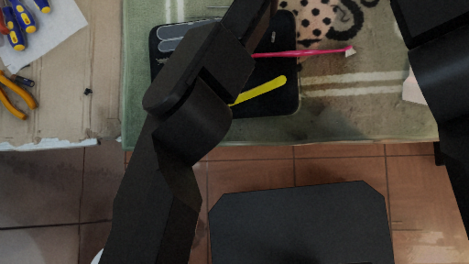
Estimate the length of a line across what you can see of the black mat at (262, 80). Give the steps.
Real size ≈ 12.5 cm
Opposite edges: (261, 57), (265, 117)
Size in the image = √((265 - 261)² + (117 - 57)²) = 60 px
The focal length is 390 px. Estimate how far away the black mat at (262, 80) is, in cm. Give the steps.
Depth = focal length × real size / size in the image = 390 × 12.5 / 60 = 81.2 cm
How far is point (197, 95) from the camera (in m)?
0.540
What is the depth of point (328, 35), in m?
0.803
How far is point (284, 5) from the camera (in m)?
0.826
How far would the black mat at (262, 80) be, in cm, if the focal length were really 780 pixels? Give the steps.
Depth = focal length × real size / size in the image = 780 × 12.5 / 60 = 162.5 cm
